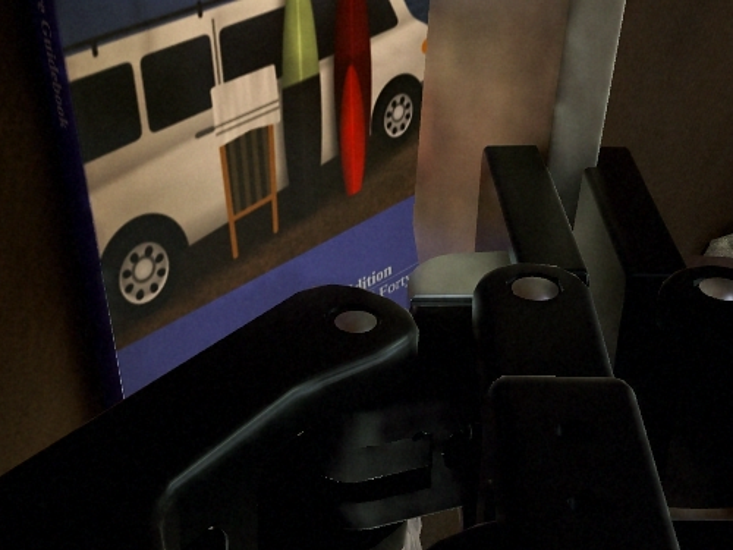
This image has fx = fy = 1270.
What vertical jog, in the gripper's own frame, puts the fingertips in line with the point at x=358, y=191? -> You'd move 7.7 cm down.
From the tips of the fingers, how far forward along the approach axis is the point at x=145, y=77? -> About 12.8 cm.
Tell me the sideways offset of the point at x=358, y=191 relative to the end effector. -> That's 1.9 cm left.
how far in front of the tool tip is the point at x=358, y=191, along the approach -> 17.7 cm in the pointing direction.
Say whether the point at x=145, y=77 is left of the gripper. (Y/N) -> Y.
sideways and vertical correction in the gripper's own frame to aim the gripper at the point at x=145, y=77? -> It's 7.0 cm left and 2.6 cm down in the gripper's frame.
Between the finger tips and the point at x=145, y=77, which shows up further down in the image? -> The finger tips are further down in the image.
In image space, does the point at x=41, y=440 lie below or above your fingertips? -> The point at x=41, y=440 appears below the fingertips in the shot.
